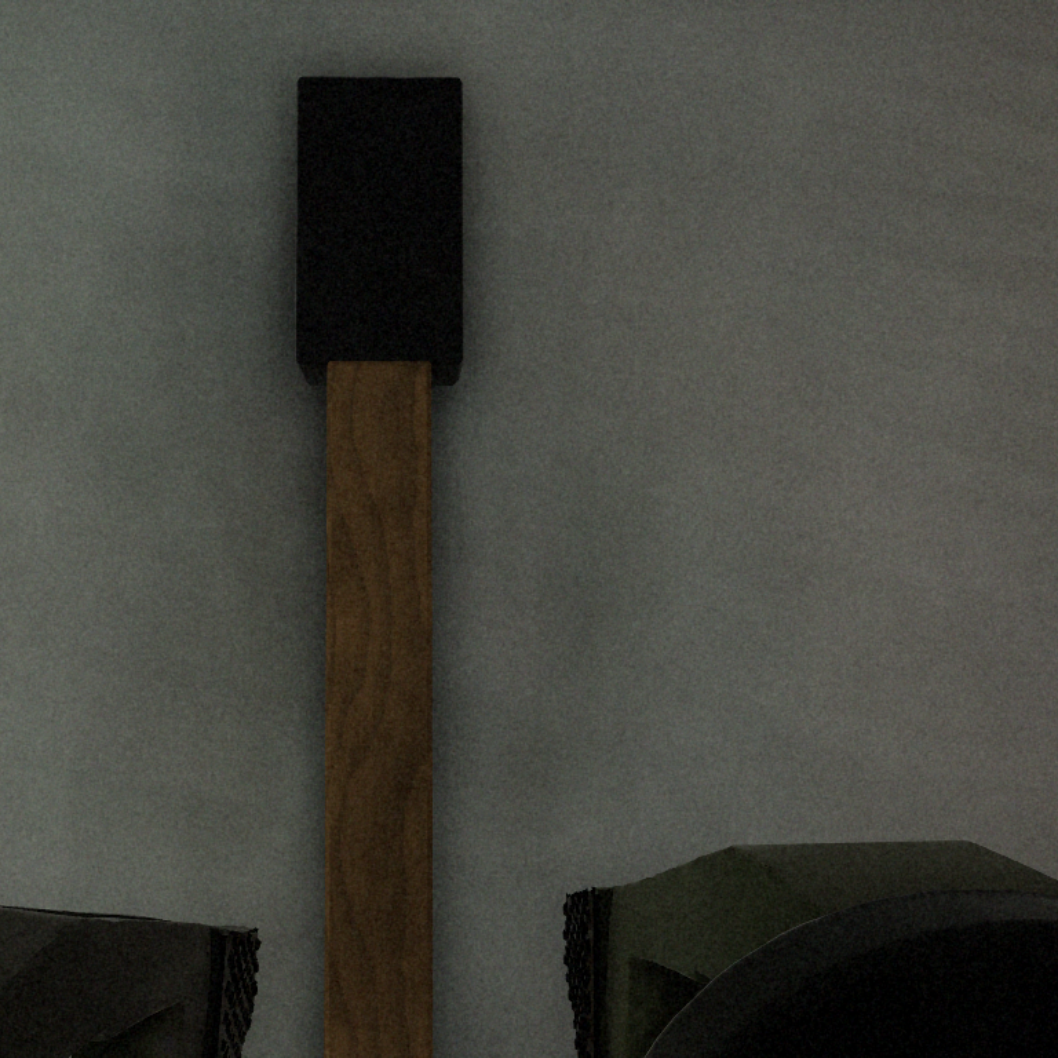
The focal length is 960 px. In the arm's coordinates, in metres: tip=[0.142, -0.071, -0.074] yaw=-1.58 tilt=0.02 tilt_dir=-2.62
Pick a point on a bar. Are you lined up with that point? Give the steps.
Bar: at (376, 284)
Going straight down, the gripper lands at: (410, 924)
Error right in the picture ≈ -0.005 m
Error up in the picture ≈ 0.096 m
Picture right, in the arm's axes = (cos(yaw), sin(yaw)) = (cos(-1.58), sin(-1.58)) = (-0.009, -1.000)
Picture up, in the arm's axes = (-sin(yaw), cos(yaw)) = (1.000, -0.009)
Move = error right × picture right + error up × picture up = -0.005 × (-0.009, -1.000) + 0.096 × (1.000, -0.009) = (0.096, 0.004) m
Target = tip + move = (0.142, -0.071) + (0.096, 0.004) = (0.238, -0.067) m
Length of the move = √(0.096² + 0.004²) = 0.096 m
Lined up (within 0.02 m)? 0.096 ≥ 0.02, so no
